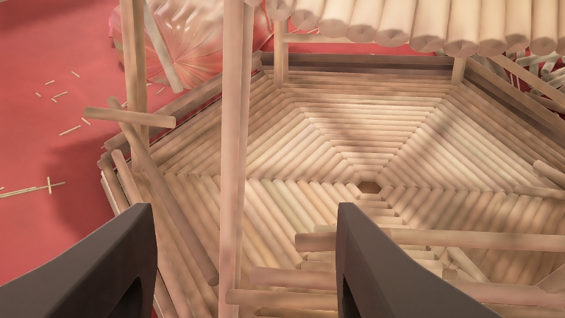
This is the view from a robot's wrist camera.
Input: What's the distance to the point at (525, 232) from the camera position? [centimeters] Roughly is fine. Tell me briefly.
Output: The camera depth at the point at (525, 232) is 26 cm.
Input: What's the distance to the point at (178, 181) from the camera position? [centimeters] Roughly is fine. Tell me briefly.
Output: The camera depth at the point at (178, 181) is 29 cm.
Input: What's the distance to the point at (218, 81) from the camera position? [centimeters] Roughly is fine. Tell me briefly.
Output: The camera depth at the point at (218, 81) is 34 cm.
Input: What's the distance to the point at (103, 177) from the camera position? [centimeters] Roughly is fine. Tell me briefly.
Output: The camera depth at the point at (103, 177) is 29 cm.
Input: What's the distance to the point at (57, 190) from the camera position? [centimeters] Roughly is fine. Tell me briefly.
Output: The camera depth at the point at (57, 190) is 30 cm.
